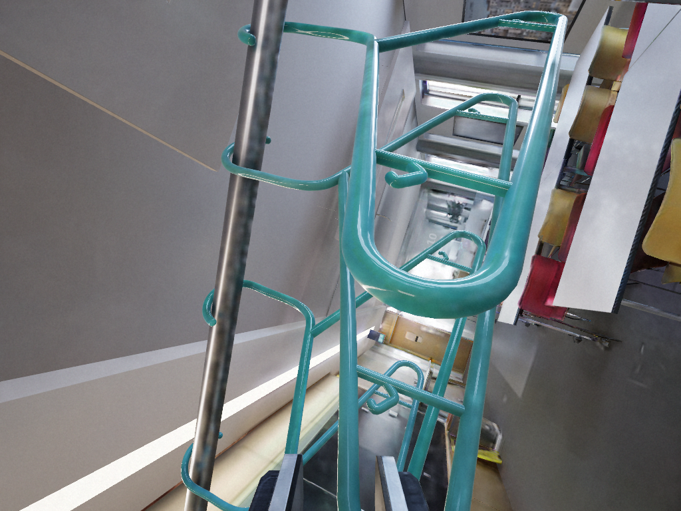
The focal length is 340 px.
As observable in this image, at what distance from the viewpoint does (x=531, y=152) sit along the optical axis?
12.5 centimetres

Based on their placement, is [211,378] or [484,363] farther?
[211,378]

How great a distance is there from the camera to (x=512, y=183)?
112 mm

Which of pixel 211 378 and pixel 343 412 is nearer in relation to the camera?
pixel 343 412

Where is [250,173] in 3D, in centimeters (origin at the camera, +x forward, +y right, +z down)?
(26.9, -7.0, -6.4)

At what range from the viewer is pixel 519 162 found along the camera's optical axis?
4.82 inches

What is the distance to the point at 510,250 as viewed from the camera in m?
0.09

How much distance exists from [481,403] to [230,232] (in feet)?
0.78

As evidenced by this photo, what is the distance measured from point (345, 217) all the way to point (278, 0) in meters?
0.25

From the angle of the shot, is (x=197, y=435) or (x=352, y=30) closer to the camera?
(x=352, y=30)

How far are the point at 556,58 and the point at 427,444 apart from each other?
0.27 m

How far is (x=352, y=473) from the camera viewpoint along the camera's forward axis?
126 mm

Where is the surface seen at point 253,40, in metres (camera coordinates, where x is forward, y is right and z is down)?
(0.253, -0.064, -0.158)

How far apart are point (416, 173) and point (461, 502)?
0.11 metres

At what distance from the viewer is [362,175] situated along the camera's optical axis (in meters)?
0.11

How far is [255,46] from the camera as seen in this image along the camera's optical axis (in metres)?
0.27

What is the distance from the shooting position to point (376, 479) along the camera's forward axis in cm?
12.1
